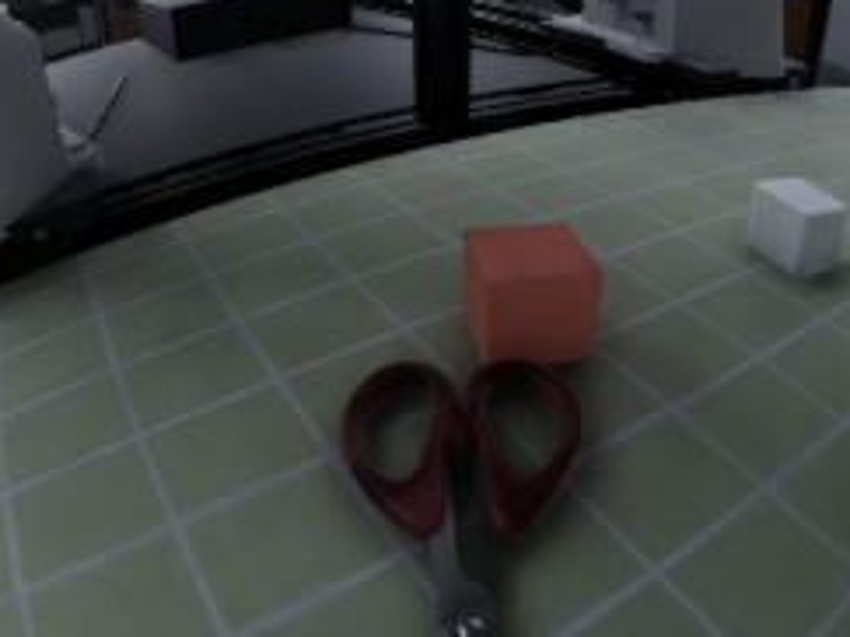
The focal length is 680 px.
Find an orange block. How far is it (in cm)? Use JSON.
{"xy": [529, 274], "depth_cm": 18.9}
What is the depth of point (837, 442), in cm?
19.0
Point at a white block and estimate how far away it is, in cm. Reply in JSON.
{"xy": [781, 225], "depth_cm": 25.4}
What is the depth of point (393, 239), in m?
0.274
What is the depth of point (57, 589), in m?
0.147
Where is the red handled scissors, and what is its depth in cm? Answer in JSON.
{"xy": [526, 502], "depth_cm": 16.1}
